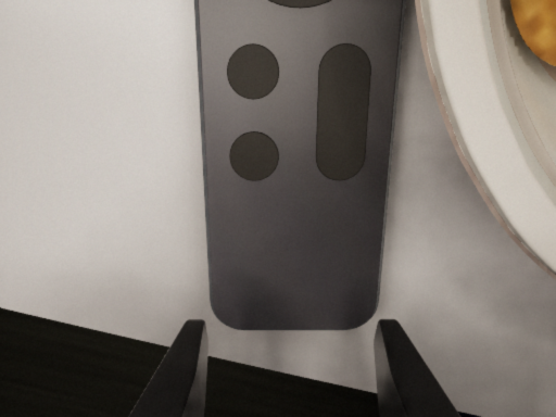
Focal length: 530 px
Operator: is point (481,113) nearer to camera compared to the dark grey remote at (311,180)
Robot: yes
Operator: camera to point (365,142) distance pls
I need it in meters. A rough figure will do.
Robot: 0.13 m
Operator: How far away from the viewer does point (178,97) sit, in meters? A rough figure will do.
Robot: 0.13 m
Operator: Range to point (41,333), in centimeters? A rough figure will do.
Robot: 108 cm
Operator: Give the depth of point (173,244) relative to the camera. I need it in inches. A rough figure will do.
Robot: 6 in
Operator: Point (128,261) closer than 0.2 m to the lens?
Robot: yes
